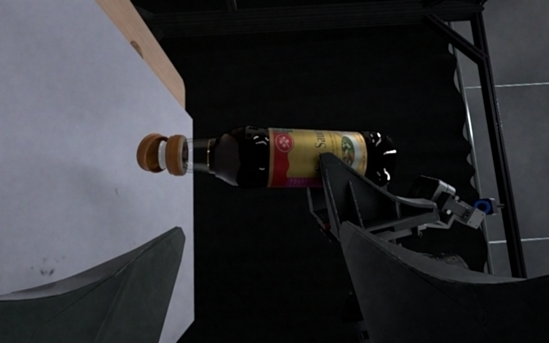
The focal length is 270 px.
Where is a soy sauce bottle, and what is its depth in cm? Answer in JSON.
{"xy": [272, 160], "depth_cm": 25.0}
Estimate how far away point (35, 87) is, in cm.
23.3
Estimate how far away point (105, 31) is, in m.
0.341
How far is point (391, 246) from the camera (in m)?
0.102
